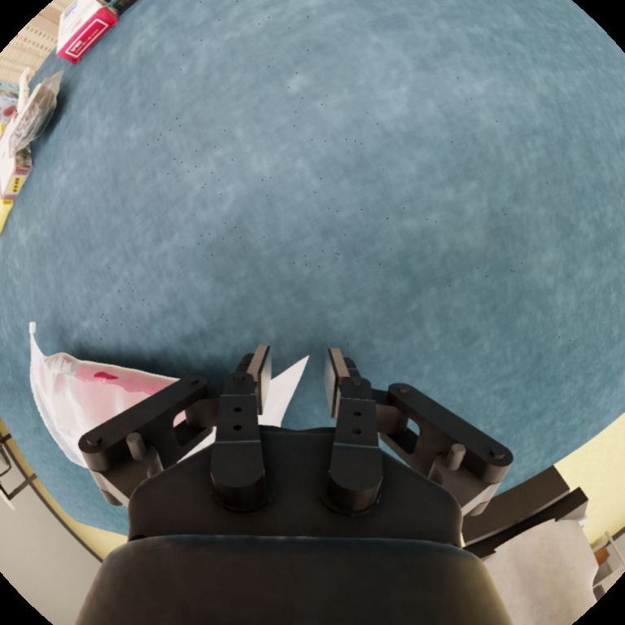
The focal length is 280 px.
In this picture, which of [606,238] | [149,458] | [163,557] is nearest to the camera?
[163,557]

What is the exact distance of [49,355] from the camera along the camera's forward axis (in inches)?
8.97

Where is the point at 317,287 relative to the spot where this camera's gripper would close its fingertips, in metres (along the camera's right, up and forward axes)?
(0.011, 0.045, 0.014)

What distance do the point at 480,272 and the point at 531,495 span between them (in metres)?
0.292

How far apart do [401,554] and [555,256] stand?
7.88 inches

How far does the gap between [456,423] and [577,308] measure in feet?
0.520

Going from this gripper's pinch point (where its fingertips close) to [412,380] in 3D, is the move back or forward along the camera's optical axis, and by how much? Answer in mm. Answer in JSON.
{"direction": "forward", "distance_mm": 19}

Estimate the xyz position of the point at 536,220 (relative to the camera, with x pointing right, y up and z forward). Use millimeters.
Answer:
(144, 59, 132)

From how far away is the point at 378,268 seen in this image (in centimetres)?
15.6

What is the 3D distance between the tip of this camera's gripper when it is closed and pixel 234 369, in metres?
0.059

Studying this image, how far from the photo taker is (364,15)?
4.44 inches

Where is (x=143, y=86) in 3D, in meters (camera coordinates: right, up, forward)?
(-0.137, 0.183, 0.145)

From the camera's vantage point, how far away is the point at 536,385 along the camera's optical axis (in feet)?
0.512

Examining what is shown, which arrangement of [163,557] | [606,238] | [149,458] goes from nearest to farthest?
[163,557]
[149,458]
[606,238]

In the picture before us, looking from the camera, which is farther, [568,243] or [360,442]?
[568,243]

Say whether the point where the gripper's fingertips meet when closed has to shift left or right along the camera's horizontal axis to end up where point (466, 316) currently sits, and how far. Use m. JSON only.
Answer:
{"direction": "right", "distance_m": 0.103}

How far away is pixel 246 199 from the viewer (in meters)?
0.158

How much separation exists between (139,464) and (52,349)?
0.298m

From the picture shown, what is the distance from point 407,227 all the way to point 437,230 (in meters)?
0.018

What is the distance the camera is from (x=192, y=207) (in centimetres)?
16.3

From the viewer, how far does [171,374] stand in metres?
0.196

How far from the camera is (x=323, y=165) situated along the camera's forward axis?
0.147 m

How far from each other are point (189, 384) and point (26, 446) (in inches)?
27.50

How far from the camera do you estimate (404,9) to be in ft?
0.348

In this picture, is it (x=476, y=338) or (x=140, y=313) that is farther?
(x=140, y=313)

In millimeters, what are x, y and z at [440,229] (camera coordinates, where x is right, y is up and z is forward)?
(74, 48, 145)
